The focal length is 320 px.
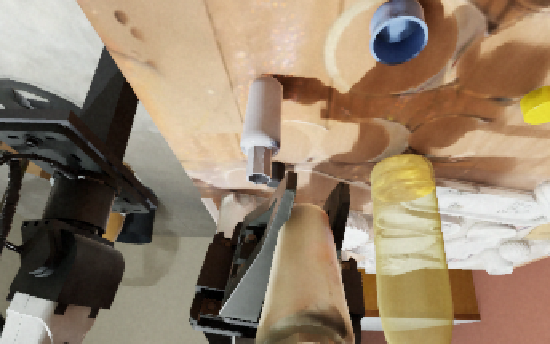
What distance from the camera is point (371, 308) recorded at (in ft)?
3.190

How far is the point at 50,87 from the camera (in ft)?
5.110

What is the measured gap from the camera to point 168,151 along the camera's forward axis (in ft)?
6.408

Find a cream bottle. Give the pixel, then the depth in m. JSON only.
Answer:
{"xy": [294, 284], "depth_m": 0.101}

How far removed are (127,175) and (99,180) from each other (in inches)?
1.48

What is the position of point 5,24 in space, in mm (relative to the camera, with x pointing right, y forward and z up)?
(-927, 1290, 498)

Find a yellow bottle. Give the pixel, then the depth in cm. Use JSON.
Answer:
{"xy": [403, 316], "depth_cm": 26.0}

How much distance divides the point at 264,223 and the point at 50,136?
253mm

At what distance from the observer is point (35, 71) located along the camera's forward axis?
4.852 ft

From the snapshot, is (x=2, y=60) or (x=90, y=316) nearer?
(x=90, y=316)

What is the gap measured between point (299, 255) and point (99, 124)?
38.9cm

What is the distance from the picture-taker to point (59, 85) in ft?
5.062

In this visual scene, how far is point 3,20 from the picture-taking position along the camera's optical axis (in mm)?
1273

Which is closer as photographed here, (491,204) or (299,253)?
(299,253)

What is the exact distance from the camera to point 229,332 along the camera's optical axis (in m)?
0.180

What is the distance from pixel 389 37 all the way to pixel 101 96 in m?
0.371

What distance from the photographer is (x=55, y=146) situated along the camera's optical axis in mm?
344

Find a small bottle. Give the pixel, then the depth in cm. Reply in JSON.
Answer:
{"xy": [264, 125], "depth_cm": 23.4}

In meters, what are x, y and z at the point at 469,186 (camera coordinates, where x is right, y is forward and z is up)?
(0.242, 0.380, -0.020)
